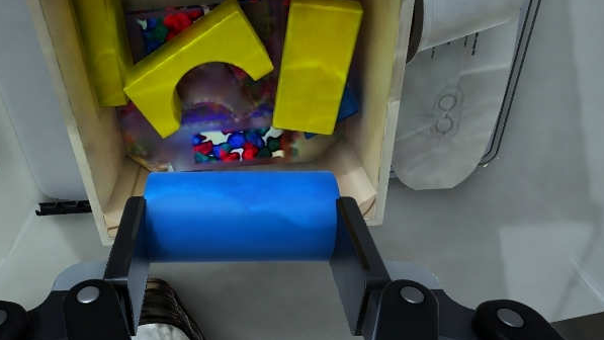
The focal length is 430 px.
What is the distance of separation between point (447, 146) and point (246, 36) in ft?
0.440

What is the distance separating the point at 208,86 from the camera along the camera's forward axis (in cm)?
21.5

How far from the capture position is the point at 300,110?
0.208m

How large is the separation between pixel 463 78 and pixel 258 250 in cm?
15.7

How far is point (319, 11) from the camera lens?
181 millimetres

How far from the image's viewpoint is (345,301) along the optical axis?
125 millimetres

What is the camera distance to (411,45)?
0.606 feet

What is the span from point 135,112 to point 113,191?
44mm

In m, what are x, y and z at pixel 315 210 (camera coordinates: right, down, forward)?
(0.003, 0.012, 0.133)

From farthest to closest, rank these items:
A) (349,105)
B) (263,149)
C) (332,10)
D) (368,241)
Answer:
(263,149)
(349,105)
(332,10)
(368,241)

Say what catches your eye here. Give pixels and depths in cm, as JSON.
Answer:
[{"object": "blue cylinder", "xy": [241, 228], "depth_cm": 12.8}, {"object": "yellow block", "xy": [330, 45], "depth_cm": 19.0}, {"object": "yellow arch", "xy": [222, 35], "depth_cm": 17.5}]

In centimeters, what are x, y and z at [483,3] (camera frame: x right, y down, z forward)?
(6.6, -6.3, 18.1)

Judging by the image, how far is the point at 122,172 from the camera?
21.5cm

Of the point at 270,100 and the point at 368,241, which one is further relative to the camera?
the point at 270,100

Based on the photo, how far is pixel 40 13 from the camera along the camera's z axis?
5.29 inches

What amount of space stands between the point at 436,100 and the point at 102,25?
6.66 inches

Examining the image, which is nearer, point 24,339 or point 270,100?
point 24,339

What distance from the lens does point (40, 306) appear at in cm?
9.0
